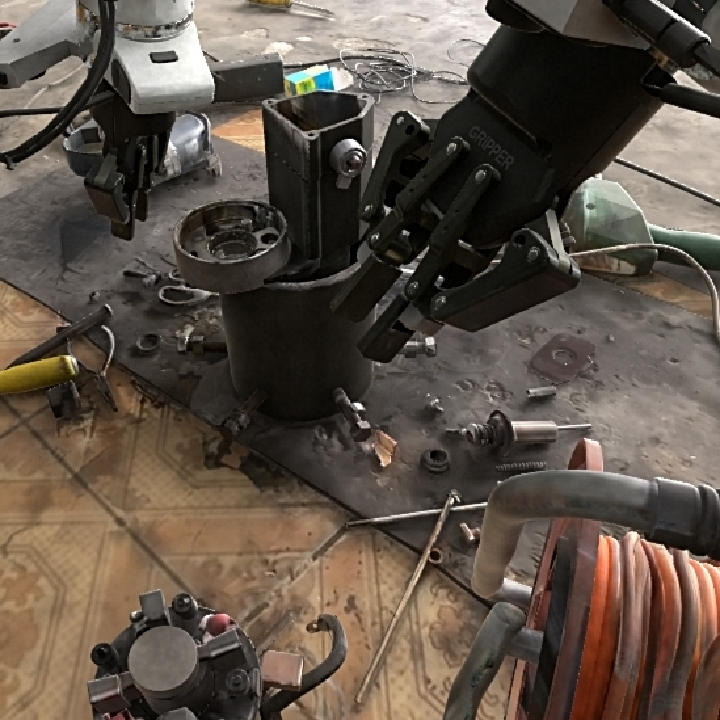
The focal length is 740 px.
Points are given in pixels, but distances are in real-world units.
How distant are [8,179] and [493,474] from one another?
759 mm

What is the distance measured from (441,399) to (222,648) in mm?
402

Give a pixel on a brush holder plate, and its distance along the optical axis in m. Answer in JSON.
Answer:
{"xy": [114, 711], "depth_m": 0.320}

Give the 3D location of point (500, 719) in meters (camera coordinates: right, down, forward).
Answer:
(0.091, 0.239, 0.501)

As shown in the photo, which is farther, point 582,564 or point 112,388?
point 112,388

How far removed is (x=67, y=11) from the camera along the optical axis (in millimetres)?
585

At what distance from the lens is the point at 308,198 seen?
52.8 cm

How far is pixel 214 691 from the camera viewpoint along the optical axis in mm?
332

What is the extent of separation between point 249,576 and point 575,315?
421 mm

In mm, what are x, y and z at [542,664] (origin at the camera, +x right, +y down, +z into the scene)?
(77, 132, 329)

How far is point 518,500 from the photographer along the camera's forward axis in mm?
291

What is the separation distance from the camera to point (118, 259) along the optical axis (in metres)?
0.828

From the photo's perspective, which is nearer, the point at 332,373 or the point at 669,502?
the point at 669,502

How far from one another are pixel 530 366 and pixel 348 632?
0.312 metres

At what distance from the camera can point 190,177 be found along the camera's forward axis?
3.113 ft

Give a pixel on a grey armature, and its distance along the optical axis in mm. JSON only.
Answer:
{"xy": [168, 655], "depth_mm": 304}

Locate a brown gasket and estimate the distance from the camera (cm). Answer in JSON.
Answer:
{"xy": [547, 366], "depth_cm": 71.7}

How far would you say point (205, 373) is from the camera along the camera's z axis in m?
0.705

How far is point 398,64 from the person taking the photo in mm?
1187
